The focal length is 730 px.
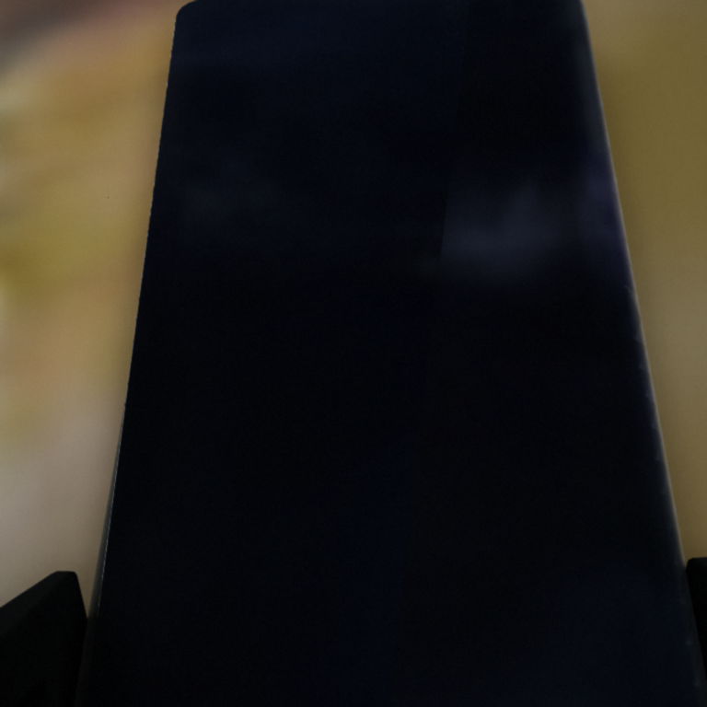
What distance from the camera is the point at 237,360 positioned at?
121mm

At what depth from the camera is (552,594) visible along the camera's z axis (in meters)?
0.10

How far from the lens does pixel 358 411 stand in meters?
0.12

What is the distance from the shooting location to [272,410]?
117 mm

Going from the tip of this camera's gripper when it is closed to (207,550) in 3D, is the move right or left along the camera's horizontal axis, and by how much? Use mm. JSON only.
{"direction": "left", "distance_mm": 25}

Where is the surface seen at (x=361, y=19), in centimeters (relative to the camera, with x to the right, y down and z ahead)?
(0.2, -7.1, 15.6)

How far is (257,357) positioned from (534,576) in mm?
55

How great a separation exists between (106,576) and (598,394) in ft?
0.26

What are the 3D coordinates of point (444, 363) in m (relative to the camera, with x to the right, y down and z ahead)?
(0.015, 0.002, 0.120)

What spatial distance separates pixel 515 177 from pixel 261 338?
0.182 ft

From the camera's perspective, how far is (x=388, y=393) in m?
0.12

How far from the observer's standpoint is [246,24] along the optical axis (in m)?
0.16

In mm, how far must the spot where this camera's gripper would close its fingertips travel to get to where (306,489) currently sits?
19

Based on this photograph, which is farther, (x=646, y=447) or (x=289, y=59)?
(x=289, y=59)

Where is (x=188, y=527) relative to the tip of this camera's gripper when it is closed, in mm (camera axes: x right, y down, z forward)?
(-28, -10, 2)

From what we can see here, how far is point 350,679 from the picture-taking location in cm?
9.9

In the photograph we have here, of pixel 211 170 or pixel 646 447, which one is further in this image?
pixel 211 170

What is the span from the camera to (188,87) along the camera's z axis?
0.15 metres

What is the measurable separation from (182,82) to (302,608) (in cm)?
10.6

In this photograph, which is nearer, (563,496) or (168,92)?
(563,496)

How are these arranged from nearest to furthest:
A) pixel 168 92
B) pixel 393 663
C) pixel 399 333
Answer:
pixel 393 663, pixel 399 333, pixel 168 92

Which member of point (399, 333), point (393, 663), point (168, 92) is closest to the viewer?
point (393, 663)

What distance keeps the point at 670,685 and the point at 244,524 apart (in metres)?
0.06

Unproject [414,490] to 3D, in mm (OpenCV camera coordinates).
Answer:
(9, 21, 111)

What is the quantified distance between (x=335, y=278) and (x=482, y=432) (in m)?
0.04

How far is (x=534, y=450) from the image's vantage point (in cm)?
11.1
